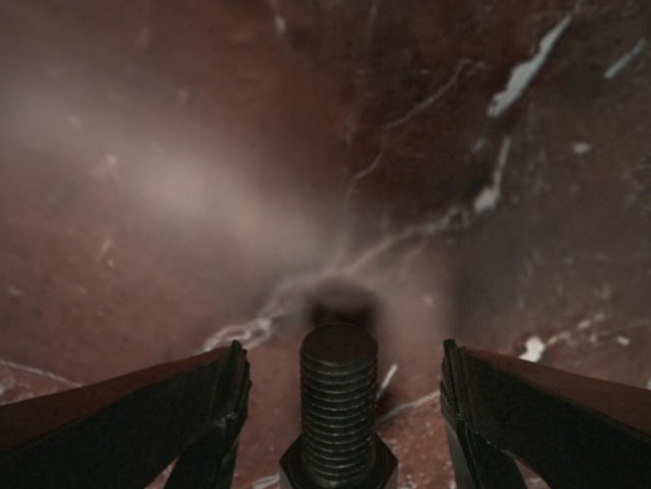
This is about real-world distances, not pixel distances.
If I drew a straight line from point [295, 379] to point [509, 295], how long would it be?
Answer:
Approximately 5.3 cm.
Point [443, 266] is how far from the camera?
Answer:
Approximately 8.6 cm.
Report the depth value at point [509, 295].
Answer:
Approximately 8.8 cm.
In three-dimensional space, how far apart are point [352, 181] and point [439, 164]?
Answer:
Approximately 1.6 cm.
